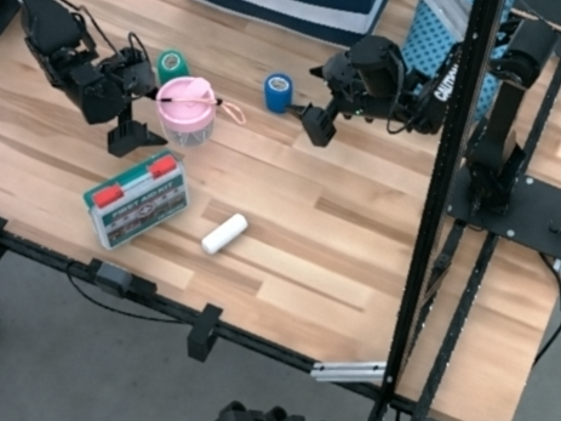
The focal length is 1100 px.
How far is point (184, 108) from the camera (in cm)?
171.6
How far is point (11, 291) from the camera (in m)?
2.492
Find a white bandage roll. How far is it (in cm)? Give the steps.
Position in the image: (239, 226)
Opposite edges: (204, 249), (244, 218)
Size in pixels = sqrt((244 - 204)**2 + (249 - 218)**2) = 51 px
Actual size ~ 7.6 cm
Depth = focal length * actual size / size in pixels = 1100 * 7.6 / 51 = 163.9 cm
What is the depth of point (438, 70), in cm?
157.1
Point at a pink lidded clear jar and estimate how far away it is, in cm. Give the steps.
Position in the image: (198, 115)
Opposite edges: (181, 77), (210, 136)
Size in pixels = sqrt((210 - 181)**2 + (136 - 77)**2) = 66 px
Actual size ~ 10.4 cm
Depth = focal length * actual size / size in pixels = 1100 * 10.4 / 66 = 173.3 cm
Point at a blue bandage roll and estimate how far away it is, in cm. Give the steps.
Position in the image: (276, 81)
Opposite edges: (278, 74), (278, 113)
Size in pixels = 113 - 74 = 39 px
Actual size ~ 6.6 cm
Depth = focal length * actual size / size in pixels = 1100 * 6.6 / 39 = 186.2 cm
